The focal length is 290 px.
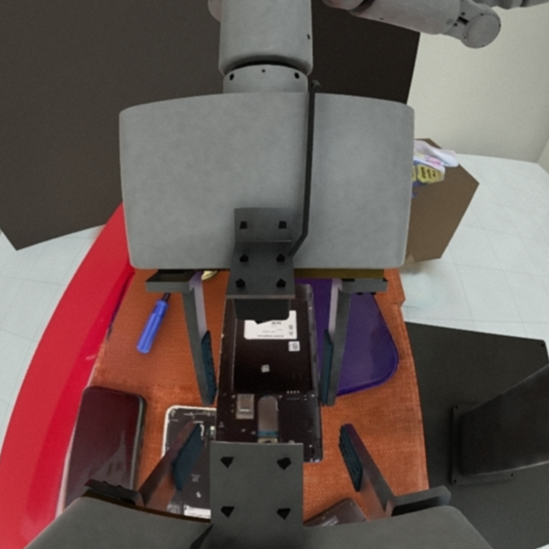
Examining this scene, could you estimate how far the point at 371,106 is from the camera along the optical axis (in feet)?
0.390

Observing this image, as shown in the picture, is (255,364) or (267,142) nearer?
(267,142)

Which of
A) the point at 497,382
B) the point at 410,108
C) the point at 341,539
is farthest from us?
the point at 497,382

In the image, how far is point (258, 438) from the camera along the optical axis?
0.179 meters

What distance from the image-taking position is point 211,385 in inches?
7.33

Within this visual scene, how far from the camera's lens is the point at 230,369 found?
0.213 meters

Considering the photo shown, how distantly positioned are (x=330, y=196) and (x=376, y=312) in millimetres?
228

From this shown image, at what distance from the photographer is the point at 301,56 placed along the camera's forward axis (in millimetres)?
117

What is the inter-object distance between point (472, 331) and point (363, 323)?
49.6 centimetres

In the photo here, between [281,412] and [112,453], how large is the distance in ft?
0.609

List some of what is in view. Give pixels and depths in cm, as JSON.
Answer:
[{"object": "blue handled screwdriver", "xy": [147, 334], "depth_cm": 30.0}]

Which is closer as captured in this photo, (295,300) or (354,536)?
(354,536)

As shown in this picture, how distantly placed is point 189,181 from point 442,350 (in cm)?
65.9

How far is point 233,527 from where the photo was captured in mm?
61

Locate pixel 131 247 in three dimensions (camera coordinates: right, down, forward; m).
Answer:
(-0.078, -0.015, 0.146)

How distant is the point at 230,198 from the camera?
0.441ft

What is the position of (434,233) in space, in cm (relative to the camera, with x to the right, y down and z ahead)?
(61.1, -16.2, 99.6)

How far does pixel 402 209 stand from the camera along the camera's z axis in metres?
0.137
